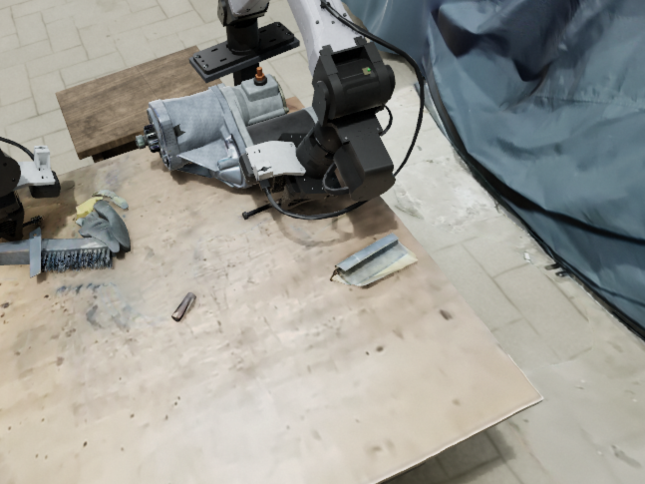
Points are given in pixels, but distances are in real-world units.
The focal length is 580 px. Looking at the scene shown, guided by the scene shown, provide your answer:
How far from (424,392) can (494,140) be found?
92.2 cm

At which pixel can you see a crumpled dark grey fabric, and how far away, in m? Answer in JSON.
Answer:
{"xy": [91, 224], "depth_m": 0.844}

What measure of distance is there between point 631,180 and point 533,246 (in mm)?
362

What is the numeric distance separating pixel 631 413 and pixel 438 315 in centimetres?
65.0

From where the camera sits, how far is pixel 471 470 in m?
1.155

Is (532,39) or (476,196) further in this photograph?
(476,196)

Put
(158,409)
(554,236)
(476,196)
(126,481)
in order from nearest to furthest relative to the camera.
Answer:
(126,481) < (158,409) < (554,236) < (476,196)

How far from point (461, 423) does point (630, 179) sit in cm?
64.5

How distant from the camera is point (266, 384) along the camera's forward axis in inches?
28.53

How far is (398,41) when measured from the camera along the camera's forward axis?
180.3 centimetres

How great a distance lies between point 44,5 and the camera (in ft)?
7.050

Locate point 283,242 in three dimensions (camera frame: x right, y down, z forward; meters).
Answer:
(-0.062, -0.001, 0.859)

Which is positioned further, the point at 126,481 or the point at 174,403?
the point at 174,403

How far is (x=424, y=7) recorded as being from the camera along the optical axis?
1.646 m

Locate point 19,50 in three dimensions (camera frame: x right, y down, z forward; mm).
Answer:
(-1115, -708, 1962)

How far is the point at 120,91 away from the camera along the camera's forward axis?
1.408 metres

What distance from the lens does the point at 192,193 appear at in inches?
35.94

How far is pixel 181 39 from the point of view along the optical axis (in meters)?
1.993
